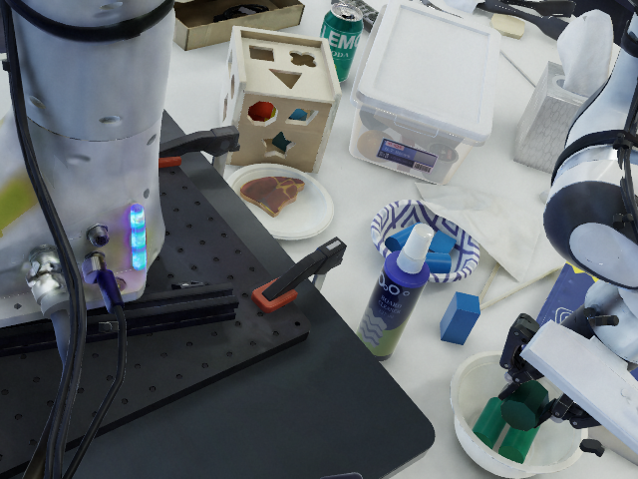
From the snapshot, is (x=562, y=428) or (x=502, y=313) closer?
(x=562, y=428)

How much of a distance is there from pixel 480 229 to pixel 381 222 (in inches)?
5.77

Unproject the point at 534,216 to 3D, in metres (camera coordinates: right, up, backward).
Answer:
(0.327, 0.035, -1.219)

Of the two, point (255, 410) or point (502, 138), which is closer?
point (255, 410)

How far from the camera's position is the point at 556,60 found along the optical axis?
1.616m

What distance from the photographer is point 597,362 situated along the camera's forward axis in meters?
0.679

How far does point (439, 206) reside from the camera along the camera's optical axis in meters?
1.112

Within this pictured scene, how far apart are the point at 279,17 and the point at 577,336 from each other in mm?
921

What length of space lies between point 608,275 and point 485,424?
302 millimetres

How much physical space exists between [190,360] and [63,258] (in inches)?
6.64

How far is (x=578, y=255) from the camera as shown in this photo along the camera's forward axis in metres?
0.635

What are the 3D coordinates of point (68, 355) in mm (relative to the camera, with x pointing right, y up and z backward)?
(-175, -81, -559)

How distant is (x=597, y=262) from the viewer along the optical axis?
2.071ft

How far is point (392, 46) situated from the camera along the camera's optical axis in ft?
4.094

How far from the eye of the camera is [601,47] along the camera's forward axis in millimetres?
1212

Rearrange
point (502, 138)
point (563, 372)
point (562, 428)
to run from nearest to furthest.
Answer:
point (563, 372) → point (562, 428) → point (502, 138)

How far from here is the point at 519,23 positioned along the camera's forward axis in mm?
1669
